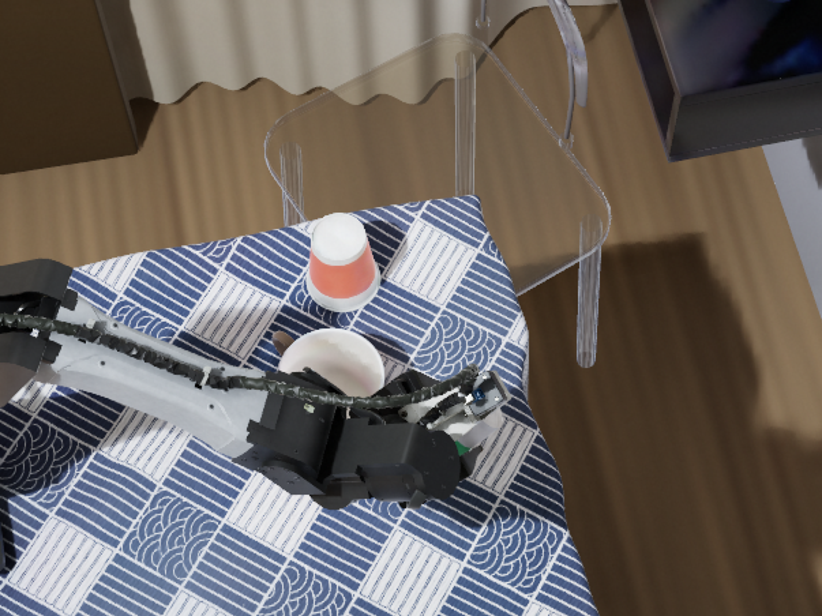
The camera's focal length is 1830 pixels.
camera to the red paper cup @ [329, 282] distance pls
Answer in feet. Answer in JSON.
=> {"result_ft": 6.0}
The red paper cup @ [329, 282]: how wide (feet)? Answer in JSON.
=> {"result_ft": 0.2}
